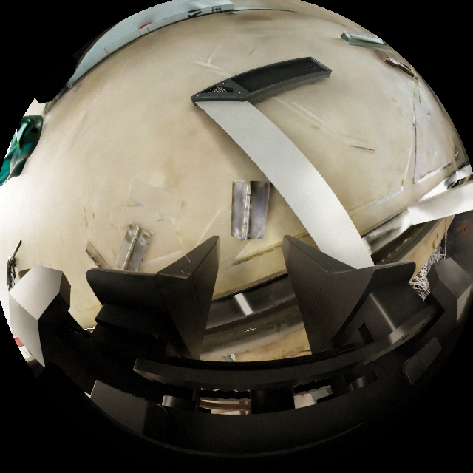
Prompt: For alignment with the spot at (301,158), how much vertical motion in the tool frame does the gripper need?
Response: 5.5cm up in the tool frame.

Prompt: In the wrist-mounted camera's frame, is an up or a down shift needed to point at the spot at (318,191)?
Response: Up, in the image.

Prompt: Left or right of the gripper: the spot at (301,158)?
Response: Should be right.

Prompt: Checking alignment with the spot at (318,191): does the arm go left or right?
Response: Right, no doubt.

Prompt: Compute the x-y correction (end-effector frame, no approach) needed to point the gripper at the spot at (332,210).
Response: Shift it 6.8cm right and 1.8cm up.

